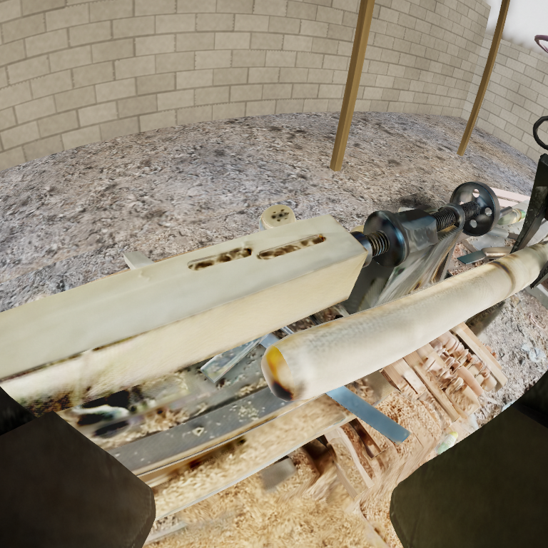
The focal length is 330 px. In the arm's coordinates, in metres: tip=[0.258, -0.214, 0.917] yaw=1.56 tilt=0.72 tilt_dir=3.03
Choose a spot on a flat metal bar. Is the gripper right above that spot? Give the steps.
Flat metal bar: at (394, 429)
Where the gripper would land: (239, 532)
Offset right in the image ≈ 0.189 m
Offset up in the image ≈ 0.113 m
Image right, in the arm's axes = (cos(yaw), sin(yaw)) = (cos(1.56), sin(1.56)) = (0.011, 1.000)
Image up, in the arm's axes = (-sin(yaw), cos(yaw)) = (-1.000, 0.011)
Move = offset right · image right + offset up · image up = 0.189 · (0.011, 1.000) + 0.113 · (-1.000, 0.011) = (-0.111, 0.190) m
Goal = tip + move = (0.258, -0.214) + (-0.111, 0.190) = (0.147, -0.024) m
Distance to move = √((-0.111)² + 0.190²) = 0.220 m
Lined up (within 0.02 m)? 0.220 ≥ 0.02, so no
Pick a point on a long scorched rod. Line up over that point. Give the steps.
Long scorched rod: at (301, 373)
Where the gripper would land: (239, 532)
Offset right in the image ≈ 0.015 m
Offset up in the image ≈ 0.051 m
Image right, in the arm's axes = (cos(yaw), sin(yaw)) = (cos(1.56), sin(1.56)) = (0.011, 1.000)
Image up, in the arm's axes = (-sin(yaw), cos(yaw)) = (-1.000, 0.011)
Move = offset right · image right + offset up · image up = 0.015 · (0.011, 1.000) + 0.051 · (-1.000, 0.011) = (-0.051, 0.016) m
Goal = tip + move = (0.258, -0.214) + (-0.051, 0.016) = (0.207, -0.198) m
Distance to move = √((-0.051)² + 0.016²) = 0.053 m
Already lined up (within 0.02 m)? 0.053 ≥ 0.02, so no
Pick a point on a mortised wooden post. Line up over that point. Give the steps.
Mortised wooden post: at (124, 324)
Where the gripper would land: (239, 532)
Offset right in the image ≈ -0.099 m
Offset up in the image ≈ 0.123 m
Image right, in the arm's axes = (cos(yaw), sin(yaw)) = (cos(1.56), sin(1.56)) = (0.011, 1.000)
Image up, in the arm's axes = (-sin(yaw), cos(yaw)) = (-1.000, 0.011)
Move = offset right · image right + offset up · image up = -0.099 · (0.011, 1.000) + 0.123 · (-1.000, 0.011) = (-0.124, -0.098) m
Goal = tip + move = (0.258, -0.214) + (-0.124, -0.098) = (0.134, -0.312) m
Distance to move = √((-0.124)² + (-0.098)²) = 0.158 m
Already lined up (within 0.02 m)? 0.158 ≥ 0.02, so no
